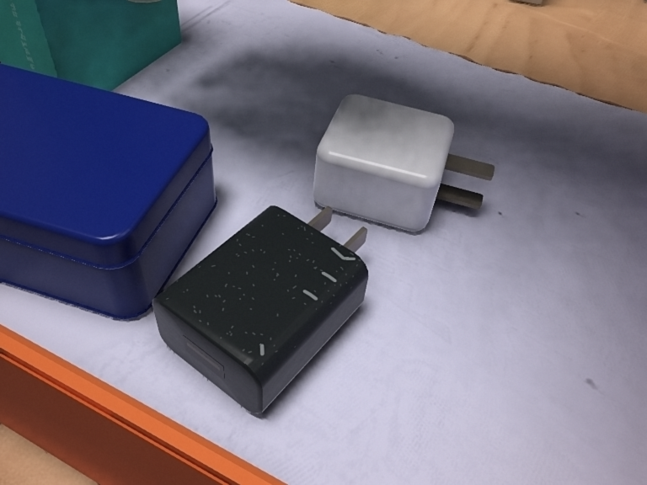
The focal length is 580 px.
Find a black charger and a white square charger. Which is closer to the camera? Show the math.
Black charger: at (235, 325), depth ≈ 12.7 cm
White square charger: at (394, 168), depth ≈ 16.4 cm
Compare the depths: 12.7 < 16.4
Closer: black charger
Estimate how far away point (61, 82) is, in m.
0.17
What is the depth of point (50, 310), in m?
0.15
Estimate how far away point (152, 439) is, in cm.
8.7
